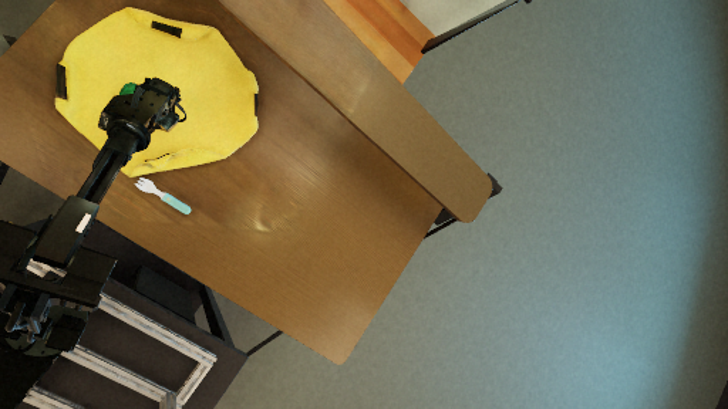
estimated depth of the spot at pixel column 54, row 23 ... 69.9 centimetres
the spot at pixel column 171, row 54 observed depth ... 76.9 centimetres
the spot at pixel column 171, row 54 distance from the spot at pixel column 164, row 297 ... 61.8 centimetres
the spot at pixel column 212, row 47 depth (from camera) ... 79.7 centimetres
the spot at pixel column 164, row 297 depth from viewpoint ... 109.2 centimetres
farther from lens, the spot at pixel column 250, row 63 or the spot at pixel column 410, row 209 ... the spot at pixel column 410, row 209
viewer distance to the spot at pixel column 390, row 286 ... 98.3 centimetres
